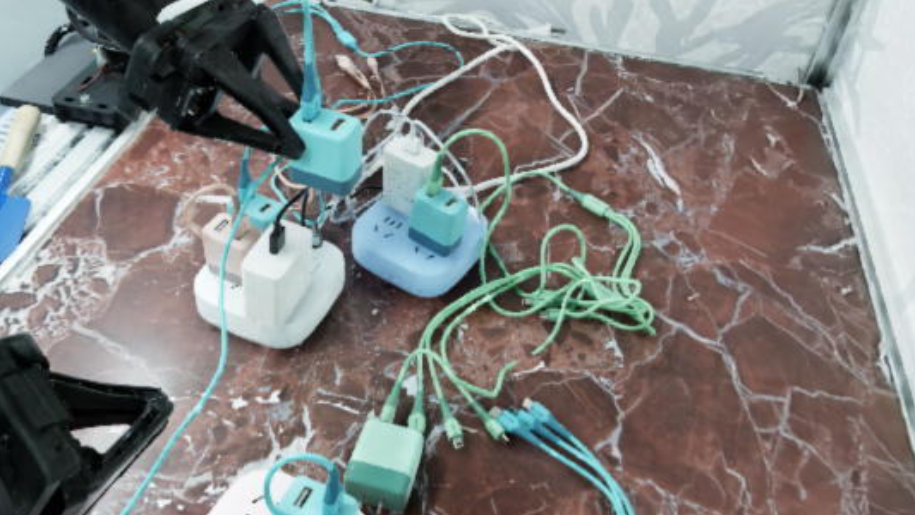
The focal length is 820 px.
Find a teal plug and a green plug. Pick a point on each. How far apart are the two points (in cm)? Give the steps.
Teal plug: pixel (333, 138), depth ≈ 47.8 cm
Green plug: pixel (369, 474), depth ≈ 51.5 cm
Difference in the image plane ≈ 21.2 cm
Depth difference = 51.5 - 47.8 = 3.7 cm
Straight-line distance = √(difference in the image plane² + depth difference²) = √(21.2² + 3.7²) = 21.5 cm
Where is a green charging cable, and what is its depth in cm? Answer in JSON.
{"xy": [625, 222], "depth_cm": 76.3}
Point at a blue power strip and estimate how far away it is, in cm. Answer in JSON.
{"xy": [373, 232], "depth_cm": 68.4}
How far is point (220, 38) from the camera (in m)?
0.47
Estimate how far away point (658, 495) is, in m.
0.55
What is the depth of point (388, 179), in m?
0.69
